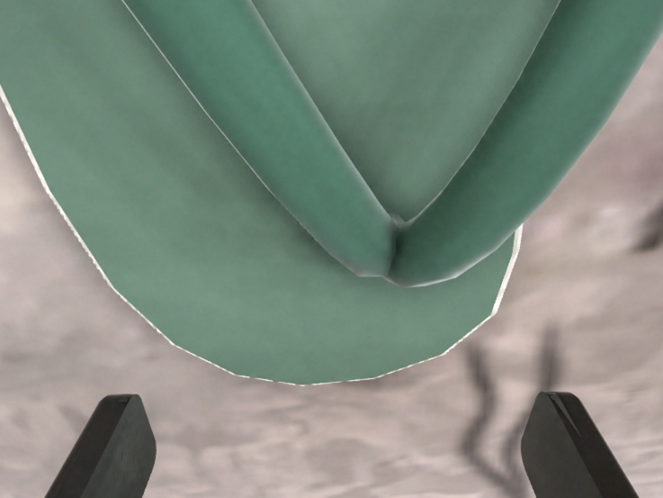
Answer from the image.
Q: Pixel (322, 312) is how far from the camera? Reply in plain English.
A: Looking through the camera, pixel (322, 312) is about 3.6 in away.
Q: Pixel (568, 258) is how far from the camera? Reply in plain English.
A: Looking through the camera, pixel (568, 258) is about 4.3 in away.
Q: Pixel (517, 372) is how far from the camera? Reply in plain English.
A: Looking through the camera, pixel (517, 372) is about 5.2 in away.
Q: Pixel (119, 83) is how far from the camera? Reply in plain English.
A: Looking through the camera, pixel (119, 83) is about 2.6 in away.
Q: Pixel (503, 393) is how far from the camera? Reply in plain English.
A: Looking through the camera, pixel (503, 393) is about 5.4 in away.
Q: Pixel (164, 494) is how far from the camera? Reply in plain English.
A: Looking through the camera, pixel (164, 494) is about 6.5 in away.
